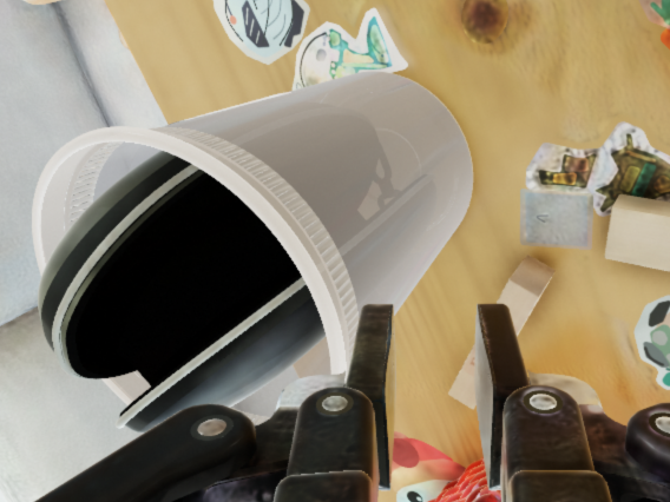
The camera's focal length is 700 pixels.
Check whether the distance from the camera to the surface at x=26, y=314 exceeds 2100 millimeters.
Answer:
no
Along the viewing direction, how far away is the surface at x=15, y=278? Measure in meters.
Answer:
The surface at x=15, y=278 lies at roughly 1.12 meters from the camera.
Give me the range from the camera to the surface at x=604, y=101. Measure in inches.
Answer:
In camera coordinates, the surface at x=604, y=101 has a depth of 10 inches.
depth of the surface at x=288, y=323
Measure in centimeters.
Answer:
The depth of the surface at x=288, y=323 is 21 centimeters.
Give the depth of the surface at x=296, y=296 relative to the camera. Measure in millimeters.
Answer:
The surface at x=296, y=296 is at a depth of 212 millimeters.
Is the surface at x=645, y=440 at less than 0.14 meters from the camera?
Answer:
yes
